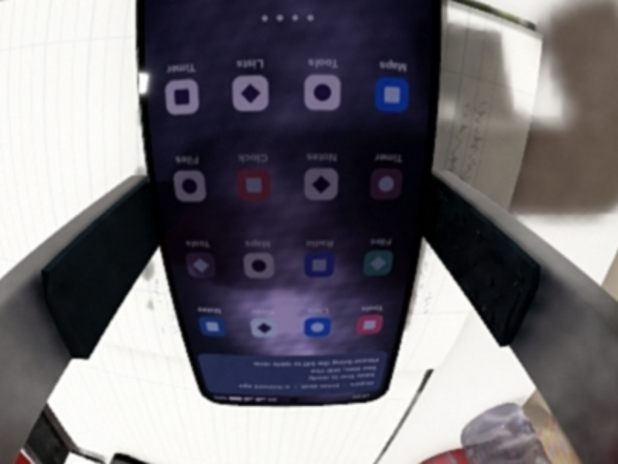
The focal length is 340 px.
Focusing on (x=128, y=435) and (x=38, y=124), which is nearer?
(x=38, y=124)

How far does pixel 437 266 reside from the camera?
0.146 metres

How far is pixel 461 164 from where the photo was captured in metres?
0.125

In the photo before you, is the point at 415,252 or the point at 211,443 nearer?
the point at 415,252

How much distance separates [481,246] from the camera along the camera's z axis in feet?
0.209

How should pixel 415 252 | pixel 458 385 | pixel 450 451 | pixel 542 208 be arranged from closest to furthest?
pixel 415 252
pixel 542 208
pixel 458 385
pixel 450 451

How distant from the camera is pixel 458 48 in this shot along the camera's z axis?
0.345ft

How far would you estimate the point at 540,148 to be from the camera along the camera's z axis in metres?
0.136

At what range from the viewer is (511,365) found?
0.683 ft

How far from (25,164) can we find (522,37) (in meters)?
0.224

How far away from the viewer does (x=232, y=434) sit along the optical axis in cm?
21.4

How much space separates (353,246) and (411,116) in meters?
0.038

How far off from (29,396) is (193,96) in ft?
0.234

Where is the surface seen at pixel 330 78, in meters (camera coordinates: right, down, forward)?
(0.005, -0.036, 0.073)

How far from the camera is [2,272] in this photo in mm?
140

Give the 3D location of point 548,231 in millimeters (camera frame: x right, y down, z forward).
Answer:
(134, 3, 158)

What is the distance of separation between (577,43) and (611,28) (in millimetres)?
34

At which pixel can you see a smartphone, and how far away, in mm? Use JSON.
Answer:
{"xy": [249, 203], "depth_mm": 86}
